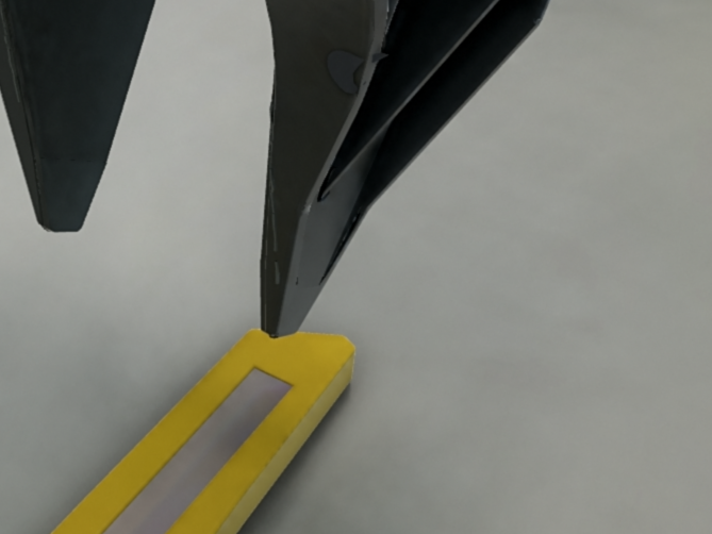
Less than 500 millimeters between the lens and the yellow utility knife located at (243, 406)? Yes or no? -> yes
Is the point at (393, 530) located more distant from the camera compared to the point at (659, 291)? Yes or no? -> no
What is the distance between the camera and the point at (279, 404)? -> ~320 millimeters
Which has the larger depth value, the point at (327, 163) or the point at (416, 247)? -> the point at (416, 247)
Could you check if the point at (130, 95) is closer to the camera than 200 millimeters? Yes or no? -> no
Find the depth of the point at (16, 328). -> ~348 millimeters
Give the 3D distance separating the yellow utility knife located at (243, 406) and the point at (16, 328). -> ~63 millimeters
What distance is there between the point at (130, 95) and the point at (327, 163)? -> ~181 millimeters
